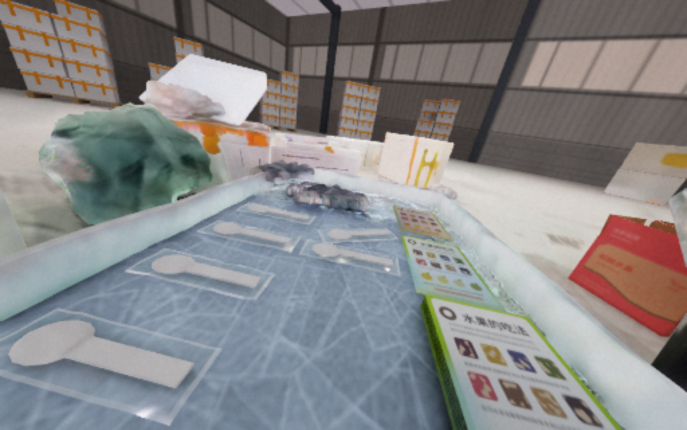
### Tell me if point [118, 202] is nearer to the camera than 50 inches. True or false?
True

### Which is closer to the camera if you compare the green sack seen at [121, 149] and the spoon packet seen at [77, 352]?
The spoon packet

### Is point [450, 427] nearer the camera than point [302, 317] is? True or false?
True

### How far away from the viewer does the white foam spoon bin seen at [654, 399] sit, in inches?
4.8 inches

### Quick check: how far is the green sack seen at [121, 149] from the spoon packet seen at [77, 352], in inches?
32.5 inches

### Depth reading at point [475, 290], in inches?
8.7 inches

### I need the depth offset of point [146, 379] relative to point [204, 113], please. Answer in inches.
-34.6 inches

